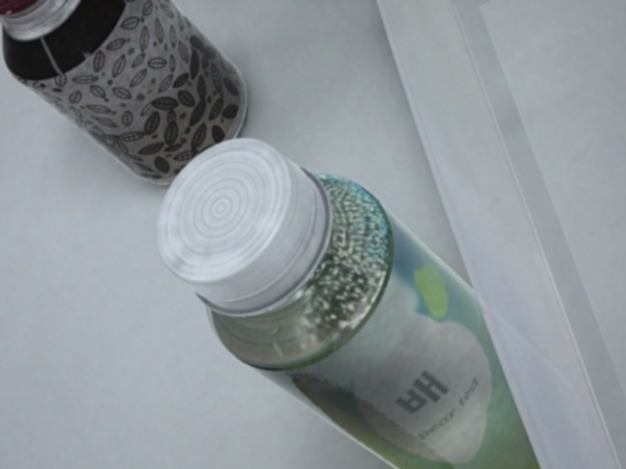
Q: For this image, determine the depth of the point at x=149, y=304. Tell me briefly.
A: Approximately 58.4 cm.
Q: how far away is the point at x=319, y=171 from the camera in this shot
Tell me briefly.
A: That's 57.0 cm.
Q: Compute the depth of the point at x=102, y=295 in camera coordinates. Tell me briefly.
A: 60.0 cm from the camera.
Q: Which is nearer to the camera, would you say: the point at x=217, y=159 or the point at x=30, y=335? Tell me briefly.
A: I'd say the point at x=217, y=159.
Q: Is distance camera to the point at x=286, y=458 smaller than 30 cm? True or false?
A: False.
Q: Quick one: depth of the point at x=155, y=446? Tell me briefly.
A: Somewhere near 54.8 cm.
